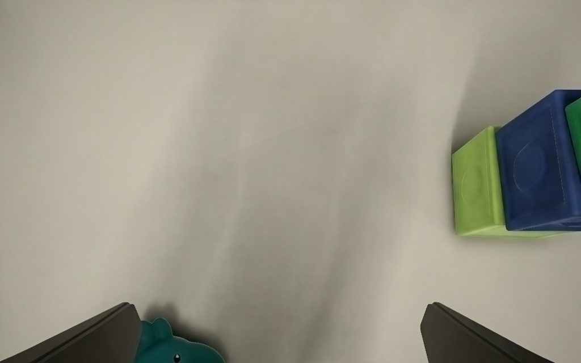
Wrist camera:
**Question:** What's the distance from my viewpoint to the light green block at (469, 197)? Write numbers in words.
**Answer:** Twenty-five centimetres

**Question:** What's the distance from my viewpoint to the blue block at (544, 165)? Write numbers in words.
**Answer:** Nineteen centimetres

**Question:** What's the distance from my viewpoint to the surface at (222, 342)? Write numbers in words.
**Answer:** Twenty-six centimetres

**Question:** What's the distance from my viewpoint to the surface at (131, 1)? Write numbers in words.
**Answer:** Thirty-one centimetres

